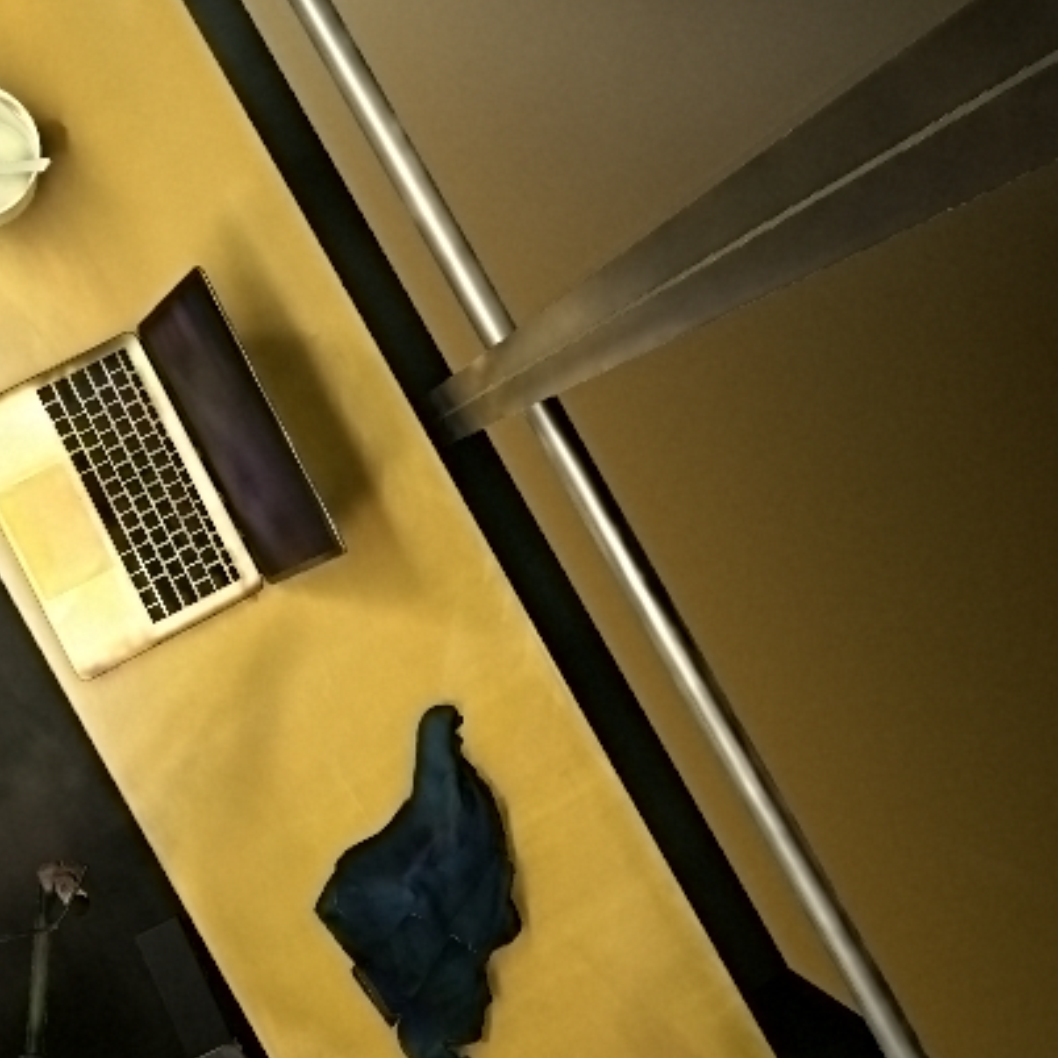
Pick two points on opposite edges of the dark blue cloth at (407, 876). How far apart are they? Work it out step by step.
Actual span ≈ 19.3 cm
Opposite edges: (342, 854), (520, 916)
Apparent span = √((520 − 342)² + (916 − 854)²) = 188 px
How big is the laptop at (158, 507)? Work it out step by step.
Actual span ≈ 30.3 cm
Opposite edges: (79, 354), (214, 615)
Apparent span = √((214 − 79)² + (615 − 354)²) = 294 px
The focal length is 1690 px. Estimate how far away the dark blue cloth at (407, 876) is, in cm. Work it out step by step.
Depth = focal length × actual span / apparent span = 1690 × 19.3 / 188 = 173.5 cm
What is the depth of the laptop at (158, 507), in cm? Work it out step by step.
Depth = focal length × actual span / apparent span = 1690 × 30.3 / 294 = 174.2 cm
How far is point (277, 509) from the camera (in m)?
1.650
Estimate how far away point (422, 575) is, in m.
1.782
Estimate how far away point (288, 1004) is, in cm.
173.0
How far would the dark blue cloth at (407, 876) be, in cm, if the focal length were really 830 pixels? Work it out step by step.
Depth = focal length × actual span / apparent span = 830 × 19.3 / 188 = 85.2 cm
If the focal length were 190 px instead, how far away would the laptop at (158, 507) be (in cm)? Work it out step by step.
Depth = focal length × actual span / apparent span = 190 × 30.3 / 294 = 19.6 cm
